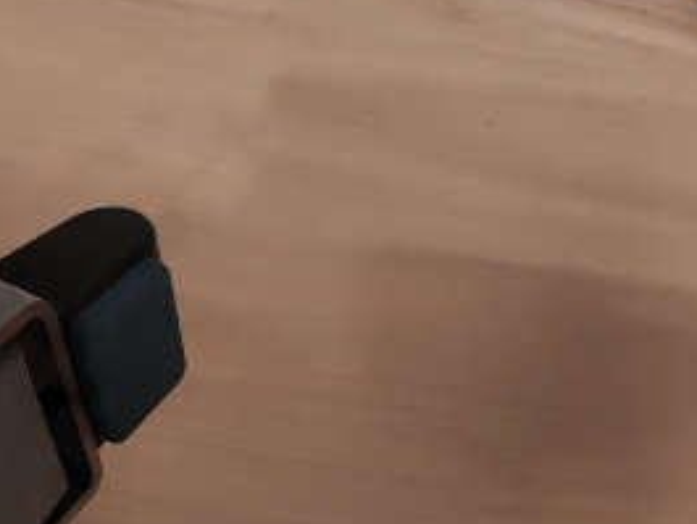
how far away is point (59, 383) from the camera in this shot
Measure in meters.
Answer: Depth: 0.104 m.
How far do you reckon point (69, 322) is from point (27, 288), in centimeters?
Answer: Roughly 0.9 cm in a straight line.
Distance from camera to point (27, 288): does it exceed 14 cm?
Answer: No
